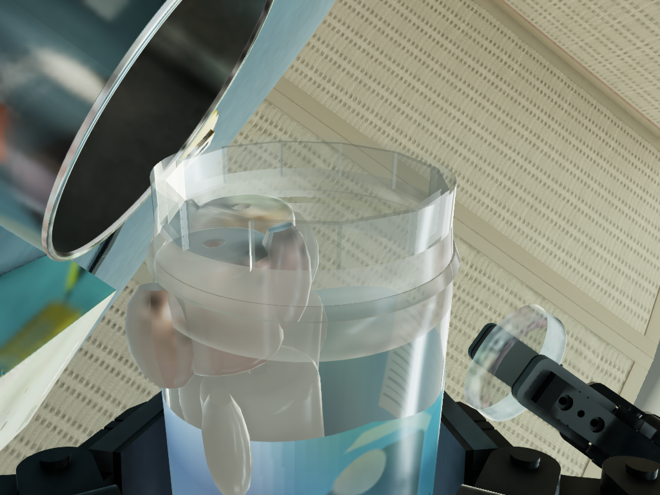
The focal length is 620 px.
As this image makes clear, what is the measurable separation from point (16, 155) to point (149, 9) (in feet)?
0.080

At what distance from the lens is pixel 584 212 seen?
1.364 meters

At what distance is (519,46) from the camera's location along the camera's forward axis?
1.410 metres

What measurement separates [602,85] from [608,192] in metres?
0.258

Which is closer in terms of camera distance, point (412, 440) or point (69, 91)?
point (69, 91)

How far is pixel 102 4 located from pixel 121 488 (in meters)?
0.083

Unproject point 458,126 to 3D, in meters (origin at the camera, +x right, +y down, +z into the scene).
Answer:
(0.276, -0.261, 1.321)

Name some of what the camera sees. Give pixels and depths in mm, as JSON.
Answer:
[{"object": "translucent rounded lobe", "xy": [150, 341], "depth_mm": 98}]

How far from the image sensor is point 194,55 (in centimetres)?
13.1

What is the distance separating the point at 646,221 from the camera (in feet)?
4.728

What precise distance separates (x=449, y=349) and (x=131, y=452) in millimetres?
1157

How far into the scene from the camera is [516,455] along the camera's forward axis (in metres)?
0.107

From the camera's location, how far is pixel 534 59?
1.420 meters

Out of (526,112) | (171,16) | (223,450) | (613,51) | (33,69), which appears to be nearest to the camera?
(33,69)

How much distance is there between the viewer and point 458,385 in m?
1.218

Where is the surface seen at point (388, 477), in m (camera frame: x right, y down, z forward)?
(0.010, 0.039, 0.103)

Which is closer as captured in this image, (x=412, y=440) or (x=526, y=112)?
(x=412, y=440)

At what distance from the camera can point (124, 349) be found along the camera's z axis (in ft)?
3.566
